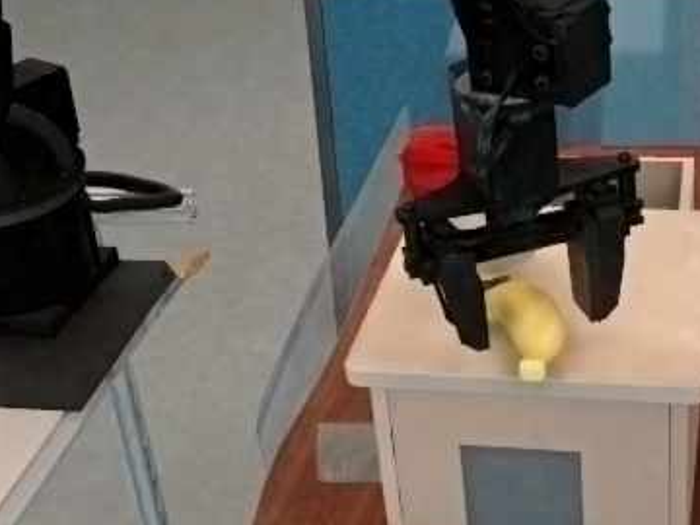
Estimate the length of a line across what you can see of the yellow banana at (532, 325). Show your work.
Real span ≈ 2.2 cm
Opposite edges: (511, 337), (559, 311)
Span in pixels = √((559 − 511)² + (337 − 311)²) = 55 px
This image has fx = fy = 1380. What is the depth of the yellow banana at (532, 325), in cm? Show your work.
Depth = focal length × real span / span in pixels = 1380 × 2.2 / 55 = 55.2 cm
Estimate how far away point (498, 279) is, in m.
0.634
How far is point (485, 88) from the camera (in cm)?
51.4
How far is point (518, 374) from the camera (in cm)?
56.6
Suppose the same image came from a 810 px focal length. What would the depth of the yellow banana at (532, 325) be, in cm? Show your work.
Depth = focal length × real span / span in pixels = 810 × 2.2 / 55 = 32.4 cm
